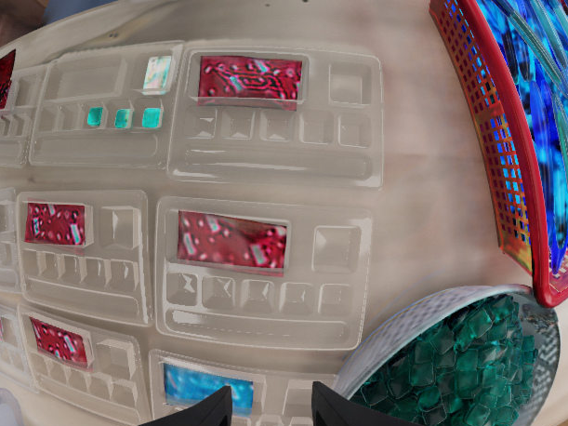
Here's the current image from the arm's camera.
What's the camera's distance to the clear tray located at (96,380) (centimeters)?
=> 19.9cm.
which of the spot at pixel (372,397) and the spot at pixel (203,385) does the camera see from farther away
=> That's the spot at pixel (203,385).
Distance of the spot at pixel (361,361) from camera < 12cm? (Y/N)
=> N
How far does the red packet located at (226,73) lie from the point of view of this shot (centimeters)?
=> 18.6cm, roughly.
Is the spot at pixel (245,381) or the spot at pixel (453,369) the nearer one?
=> The spot at pixel (453,369) is closest.
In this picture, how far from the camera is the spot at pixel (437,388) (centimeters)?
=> Estimated at 15.5cm.
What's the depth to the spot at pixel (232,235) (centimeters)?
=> The spot at pixel (232,235) sits about 19.2cm away.
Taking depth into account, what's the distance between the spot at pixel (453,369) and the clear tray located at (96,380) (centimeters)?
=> Estimated: 30.1cm.
